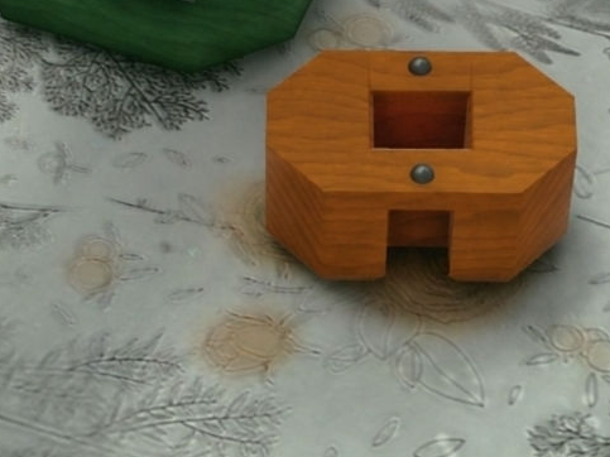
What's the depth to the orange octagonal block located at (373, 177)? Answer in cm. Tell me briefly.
76 cm.
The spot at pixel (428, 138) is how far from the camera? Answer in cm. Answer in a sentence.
The camera is 79 cm from the spot at pixel (428, 138).
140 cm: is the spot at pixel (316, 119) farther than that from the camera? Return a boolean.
false
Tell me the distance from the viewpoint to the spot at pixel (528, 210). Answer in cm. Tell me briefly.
Roughly 76 cm from the viewpoint.
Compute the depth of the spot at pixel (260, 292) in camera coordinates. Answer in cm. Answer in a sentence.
I'd say 79 cm.
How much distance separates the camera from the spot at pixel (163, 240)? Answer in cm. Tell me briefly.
About 79 cm.
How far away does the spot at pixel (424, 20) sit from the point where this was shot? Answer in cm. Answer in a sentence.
I'd say 84 cm.
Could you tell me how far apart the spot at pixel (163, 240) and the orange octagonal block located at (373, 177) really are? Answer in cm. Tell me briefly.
About 7 cm apart.
